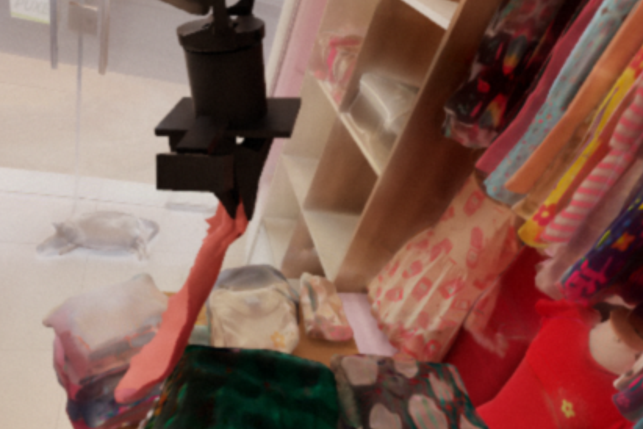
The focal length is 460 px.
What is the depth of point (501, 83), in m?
1.041
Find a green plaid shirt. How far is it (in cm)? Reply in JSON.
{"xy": [274, 406], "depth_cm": 50.7}
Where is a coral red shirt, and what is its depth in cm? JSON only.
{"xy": [199, 288], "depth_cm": 37.9}
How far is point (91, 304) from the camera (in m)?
0.792
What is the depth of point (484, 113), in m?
1.058
